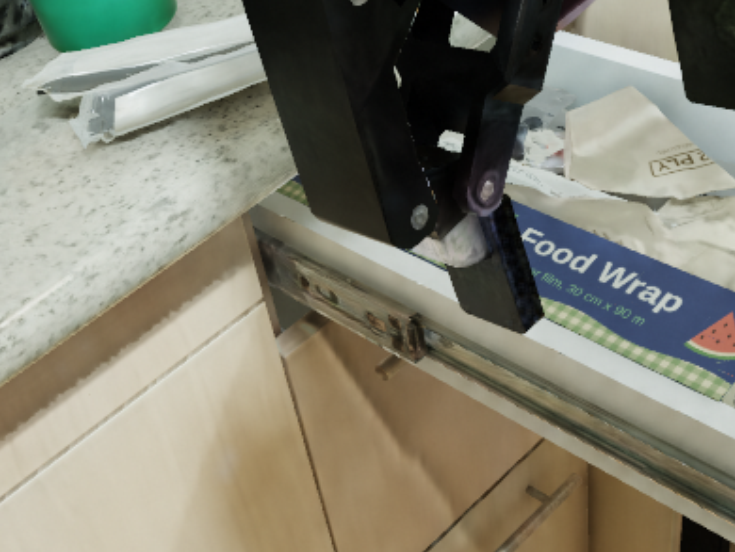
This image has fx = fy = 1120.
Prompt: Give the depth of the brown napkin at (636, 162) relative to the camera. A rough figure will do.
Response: 70 cm

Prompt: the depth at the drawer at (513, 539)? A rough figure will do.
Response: 97 cm

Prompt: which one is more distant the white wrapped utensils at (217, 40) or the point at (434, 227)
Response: The white wrapped utensils at (217, 40)

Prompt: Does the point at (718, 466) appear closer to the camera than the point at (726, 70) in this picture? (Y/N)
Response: N

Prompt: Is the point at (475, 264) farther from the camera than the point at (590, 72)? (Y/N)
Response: N

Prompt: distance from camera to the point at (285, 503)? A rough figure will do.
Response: 76 cm

